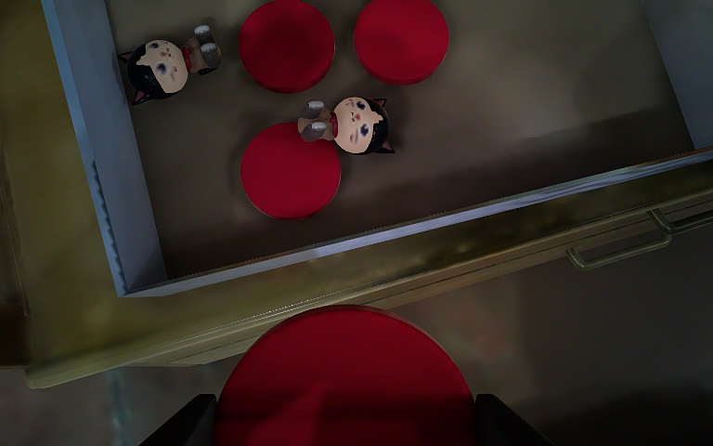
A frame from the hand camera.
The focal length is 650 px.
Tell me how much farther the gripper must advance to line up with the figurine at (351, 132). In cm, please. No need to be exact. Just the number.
18
